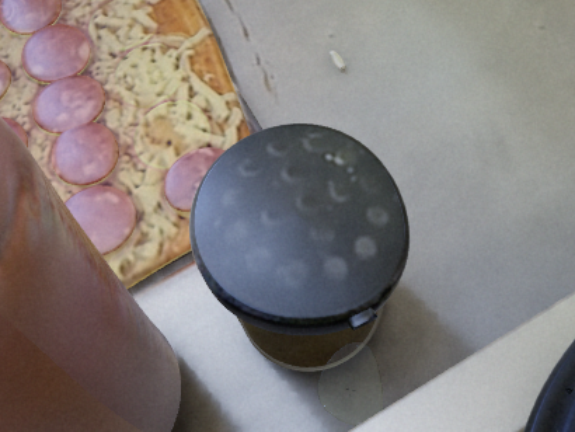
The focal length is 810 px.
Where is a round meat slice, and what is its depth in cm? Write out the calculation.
Location: (59, 58)
Endpoints: (22, 62), (88, 42)
Size in pixels = sqrt((88 - 22)^2 + (62 - 42)^2) = 69 px
Actual size: about 3.5 cm
Distance = focal length * actual size / size in pixels = 810 * 3.5 / 69 = 41.1 cm
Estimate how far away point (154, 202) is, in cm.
38.2
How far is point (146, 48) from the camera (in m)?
0.422
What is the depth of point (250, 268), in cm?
27.5
